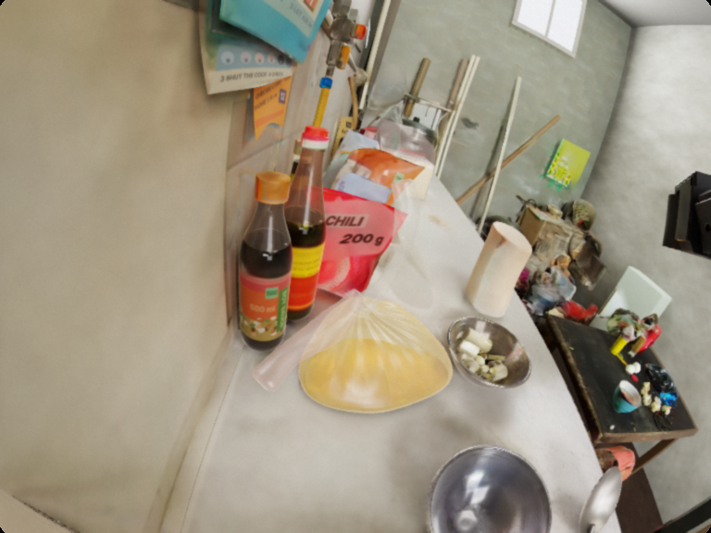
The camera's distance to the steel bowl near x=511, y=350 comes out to forty-five centimetres.
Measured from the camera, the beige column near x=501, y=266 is fifty-three centimetres away.
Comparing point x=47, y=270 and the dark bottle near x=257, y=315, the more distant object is the dark bottle near x=257, y=315.
